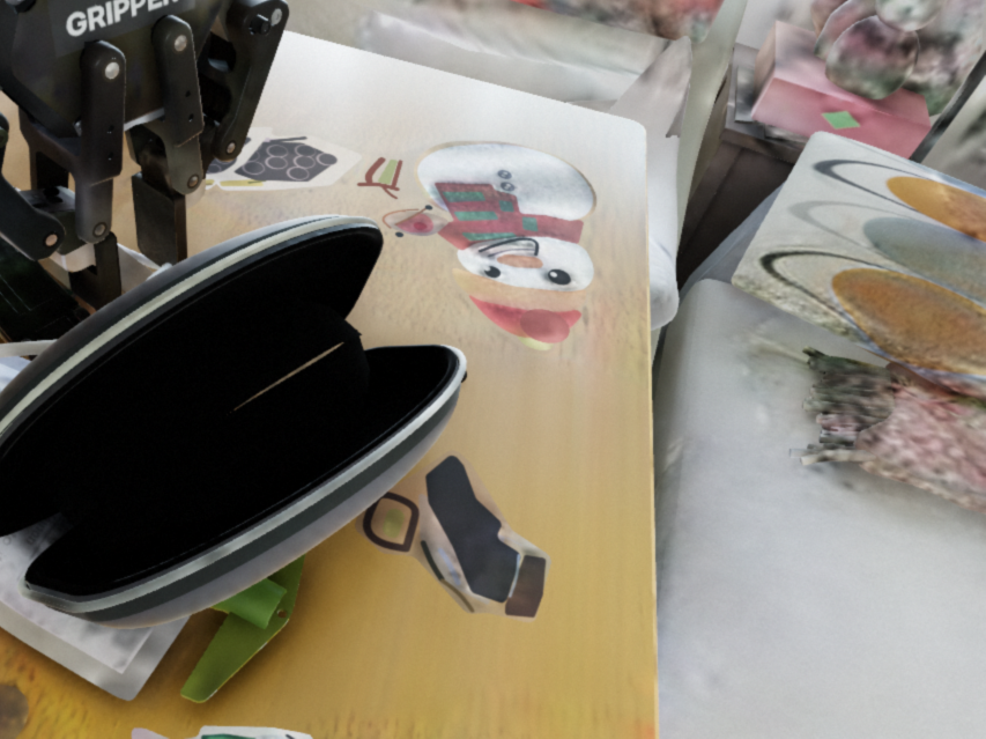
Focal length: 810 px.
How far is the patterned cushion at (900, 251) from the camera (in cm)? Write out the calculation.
Actual size ≈ 26.9 cm
Opposite edges: (855, 345), (939, 172)
Apparent size = sqrt((939 - 855)^2 + (345 - 172)^2) = 192 px
Depth = focal length * actual size / apparent size = 810 * 26.9 / 192 = 113.5 cm
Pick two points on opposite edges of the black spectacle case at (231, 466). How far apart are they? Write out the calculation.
Actual size ≈ 7.9 cm
Opposite edges: (119, 296), (294, 560)
Apparent size = sqrt((294 - 119)^2 + (560 - 296)^2) = 317 px
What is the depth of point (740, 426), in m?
1.142
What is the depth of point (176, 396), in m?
0.239
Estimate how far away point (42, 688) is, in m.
0.226
